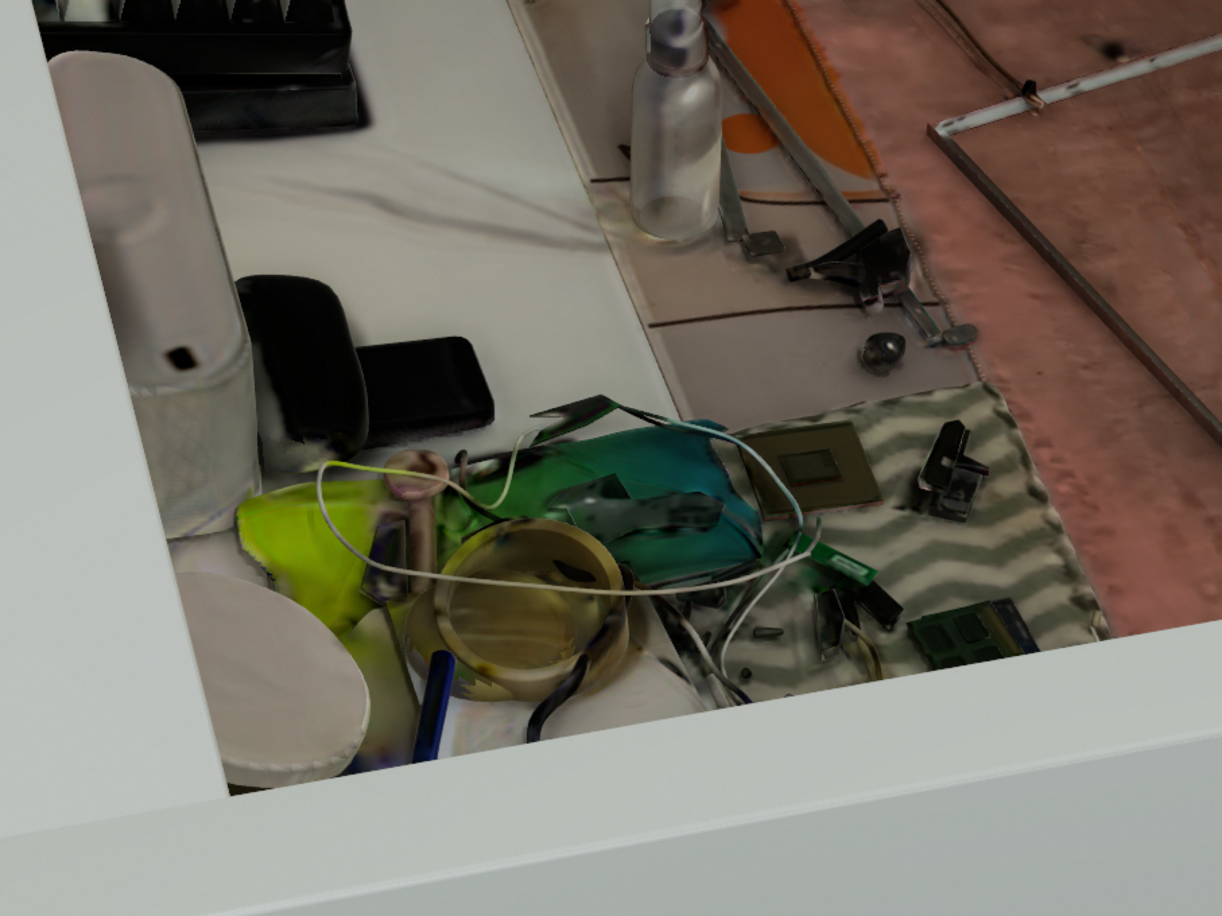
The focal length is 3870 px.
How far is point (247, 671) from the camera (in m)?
1.127
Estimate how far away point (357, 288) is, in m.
1.320
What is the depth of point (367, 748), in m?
1.152
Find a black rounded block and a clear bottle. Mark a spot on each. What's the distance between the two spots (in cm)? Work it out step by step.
Black rounded block: pixel (348, 399), depth ≈ 122.8 cm
Clear bottle: pixel (685, 212), depth ≈ 132.6 cm
Offset in the image plane ≈ 12.6 cm
Depth offset = 132.6 - 122.8 = 9.8 cm
Total distance = √(offset in the image plane² + depth offset²) = √(12.6² + 9.8²) = 16.0 cm
